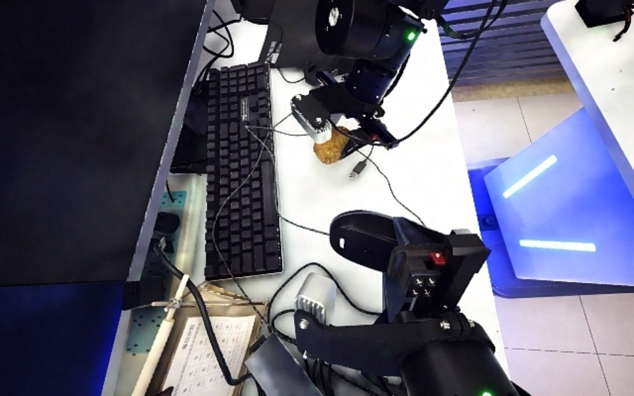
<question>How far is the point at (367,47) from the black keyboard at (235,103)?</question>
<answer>30.7cm.</answer>
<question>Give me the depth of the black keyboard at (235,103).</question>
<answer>44.2cm.</answer>
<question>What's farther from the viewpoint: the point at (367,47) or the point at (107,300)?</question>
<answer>The point at (107,300).</answer>
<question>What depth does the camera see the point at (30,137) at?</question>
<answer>17.7cm.</answer>
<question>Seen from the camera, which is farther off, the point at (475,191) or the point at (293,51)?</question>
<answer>The point at (475,191).</answer>
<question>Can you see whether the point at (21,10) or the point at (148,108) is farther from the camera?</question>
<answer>The point at (148,108).</answer>
